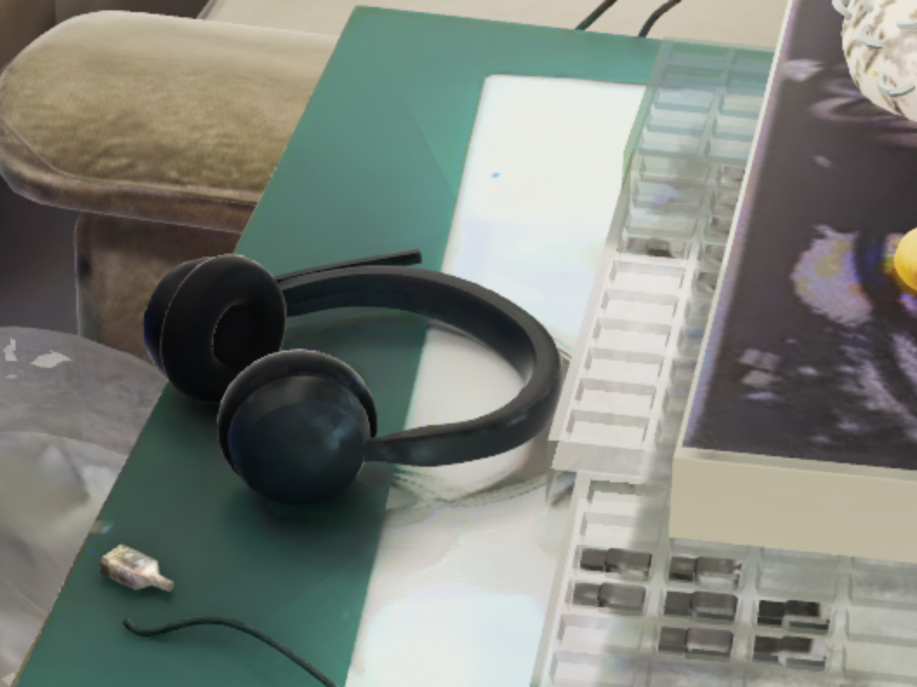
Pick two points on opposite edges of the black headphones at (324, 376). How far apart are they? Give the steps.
Physical size ≈ 17.9 cm
Endpoints: (170, 381), (564, 370)
Apparent size = √((564 − 170)² + (381 − 370)²) = 394 px
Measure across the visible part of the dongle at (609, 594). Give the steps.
Physical size ≈ 2.9 cm
Endpoints: (573, 591), (645, 598)
Apparent size = √((645 − 573)² + (598 − 591)²) = 72 px
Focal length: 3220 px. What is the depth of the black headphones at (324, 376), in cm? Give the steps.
Depth = focal length × physical size ÷ apparent size = 3220 × 17.9 ÷ 394 = 146.3 cm
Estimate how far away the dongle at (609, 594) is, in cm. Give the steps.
Depth = focal length × physical size ÷ apparent size = 3220 × 2.9 ÷ 72 = 129.7 cm
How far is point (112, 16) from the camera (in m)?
2.277
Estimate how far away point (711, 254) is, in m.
1.537
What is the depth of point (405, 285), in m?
1.534
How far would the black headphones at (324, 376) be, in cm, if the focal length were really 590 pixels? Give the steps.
Depth = focal length × physical size ÷ apparent size = 590 × 17.9 ÷ 394 = 26.8 cm
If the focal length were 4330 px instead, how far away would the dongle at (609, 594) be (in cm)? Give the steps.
Depth = focal length × physical size ÷ apparent size = 4330 × 2.9 ÷ 72 = 174.4 cm
